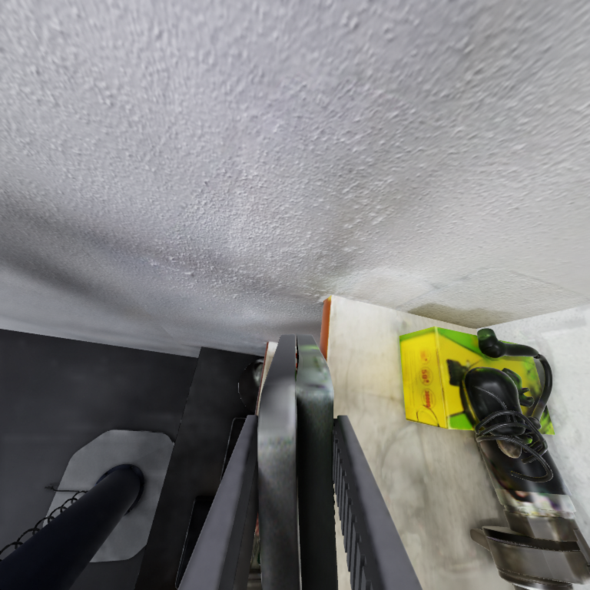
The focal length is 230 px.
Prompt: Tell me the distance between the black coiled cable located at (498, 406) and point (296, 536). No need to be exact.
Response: It's about 0.25 m.

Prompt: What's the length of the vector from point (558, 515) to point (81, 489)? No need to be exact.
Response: The distance is about 1.64 m.

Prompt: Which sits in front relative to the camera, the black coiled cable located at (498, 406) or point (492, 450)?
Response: That would be the black coiled cable located at (498, 406).

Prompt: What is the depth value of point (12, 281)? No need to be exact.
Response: 0.44 m.

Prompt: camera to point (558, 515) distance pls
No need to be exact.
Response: Maybe 0.22 m.

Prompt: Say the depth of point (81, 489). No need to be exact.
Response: Point (81, 489) sits about 1.04 m away.

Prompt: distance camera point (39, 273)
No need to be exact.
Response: About 0.38 m.

